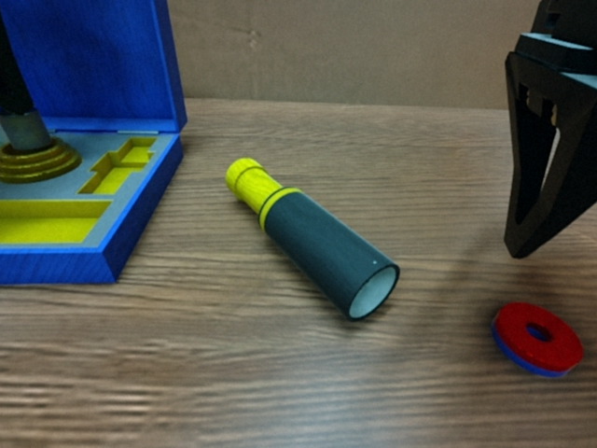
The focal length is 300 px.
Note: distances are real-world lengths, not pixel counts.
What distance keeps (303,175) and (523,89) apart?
0.702ft

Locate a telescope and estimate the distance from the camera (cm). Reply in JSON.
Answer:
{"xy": [355, 283], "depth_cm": 15.1}

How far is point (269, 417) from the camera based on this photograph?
0.437ft

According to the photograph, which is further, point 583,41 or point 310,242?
point 310,242

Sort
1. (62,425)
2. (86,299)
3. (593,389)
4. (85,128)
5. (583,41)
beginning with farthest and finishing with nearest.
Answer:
(85,128) → (86,299) → (593,389) → (62,425) → (583,41)

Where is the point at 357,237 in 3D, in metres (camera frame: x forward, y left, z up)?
(0.173, -0.034, -0.008)

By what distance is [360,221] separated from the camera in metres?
0.252

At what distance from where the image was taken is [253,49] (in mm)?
471

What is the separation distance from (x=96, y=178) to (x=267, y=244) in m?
0.150

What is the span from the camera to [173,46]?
0.977ft

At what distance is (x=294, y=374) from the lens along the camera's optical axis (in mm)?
149

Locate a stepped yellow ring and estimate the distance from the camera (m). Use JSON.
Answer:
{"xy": [45, 174], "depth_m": 0.231}

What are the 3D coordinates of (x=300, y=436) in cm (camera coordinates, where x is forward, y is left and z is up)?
(12.8, -0.1, -8.9)

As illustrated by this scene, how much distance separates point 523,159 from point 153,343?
7.55 inches

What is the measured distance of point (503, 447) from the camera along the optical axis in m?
0.128

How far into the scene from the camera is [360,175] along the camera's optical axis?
31.7 cm

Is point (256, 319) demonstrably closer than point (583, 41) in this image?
No

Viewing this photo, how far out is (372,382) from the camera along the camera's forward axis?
147mm

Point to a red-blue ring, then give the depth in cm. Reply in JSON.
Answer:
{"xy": [561, 342], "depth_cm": 15.6}

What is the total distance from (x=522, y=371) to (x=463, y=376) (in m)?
0.032
